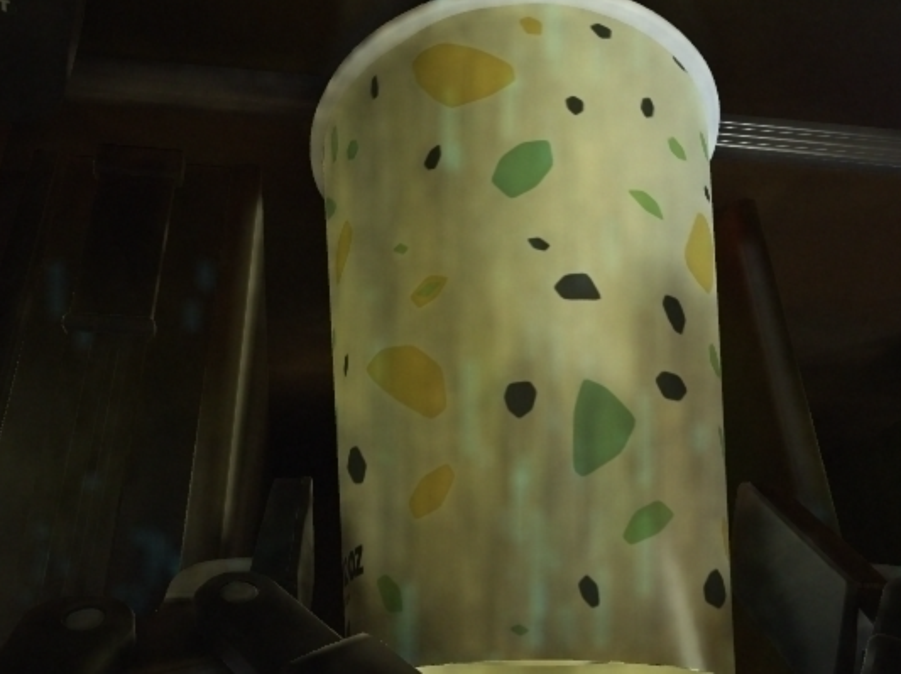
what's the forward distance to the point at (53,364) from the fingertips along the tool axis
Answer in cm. about 0.8 cm
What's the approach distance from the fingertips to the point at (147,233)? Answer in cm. about 2.6 cm
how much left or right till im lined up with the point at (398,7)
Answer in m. left: 0.023 m
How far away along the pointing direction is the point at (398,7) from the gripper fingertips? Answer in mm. about 16 mm
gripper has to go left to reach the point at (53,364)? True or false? true
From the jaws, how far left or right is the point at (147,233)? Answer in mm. left: 75 mm
